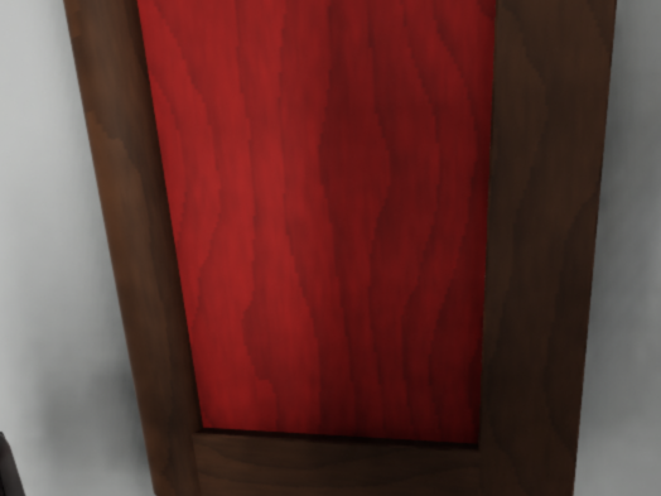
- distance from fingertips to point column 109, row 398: 2 inches
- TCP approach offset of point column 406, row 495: 1 inch
